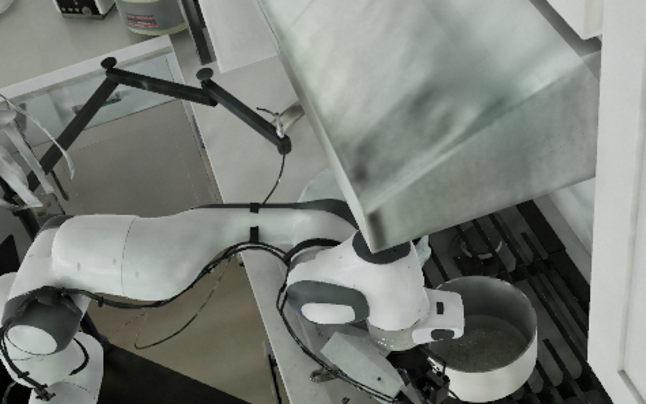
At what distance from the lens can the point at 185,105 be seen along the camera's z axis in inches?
111.45

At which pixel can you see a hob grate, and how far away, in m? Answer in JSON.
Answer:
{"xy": [561, 388], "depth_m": 1.618}

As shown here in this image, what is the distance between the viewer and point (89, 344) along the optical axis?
63.16 inches

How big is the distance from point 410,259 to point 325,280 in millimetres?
111

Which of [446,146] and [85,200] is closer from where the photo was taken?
[446,146]

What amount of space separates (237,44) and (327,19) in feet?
1.97

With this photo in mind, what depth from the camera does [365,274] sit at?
1181 millimetres

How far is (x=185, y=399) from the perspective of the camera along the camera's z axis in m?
1.99

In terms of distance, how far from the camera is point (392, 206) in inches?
33.35

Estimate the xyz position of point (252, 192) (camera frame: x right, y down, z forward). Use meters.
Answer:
(-0.158, -0.021, 2.116)

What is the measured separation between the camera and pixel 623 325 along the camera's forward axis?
0.92 metres

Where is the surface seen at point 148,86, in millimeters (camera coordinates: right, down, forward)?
(-363, -241, 1977)

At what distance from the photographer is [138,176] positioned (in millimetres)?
2957

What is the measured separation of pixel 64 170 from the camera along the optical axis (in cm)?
285.2

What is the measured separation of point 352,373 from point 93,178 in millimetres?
1827

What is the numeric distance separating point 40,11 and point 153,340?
1.09 metres

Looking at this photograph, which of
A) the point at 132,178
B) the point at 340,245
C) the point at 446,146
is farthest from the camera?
the point at 132,178

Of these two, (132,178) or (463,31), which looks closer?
(463,31)
